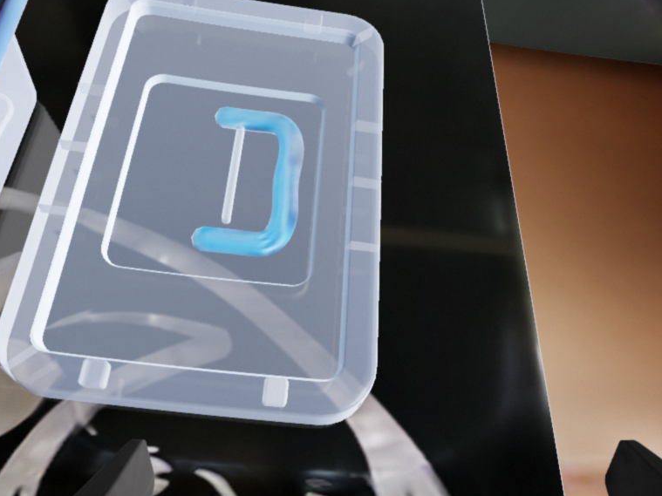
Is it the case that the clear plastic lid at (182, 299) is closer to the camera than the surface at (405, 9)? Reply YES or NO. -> YES
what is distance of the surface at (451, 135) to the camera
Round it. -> 39 centimetres
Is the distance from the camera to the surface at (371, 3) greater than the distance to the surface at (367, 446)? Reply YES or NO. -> YES
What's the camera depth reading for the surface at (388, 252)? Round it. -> 34 centimetres
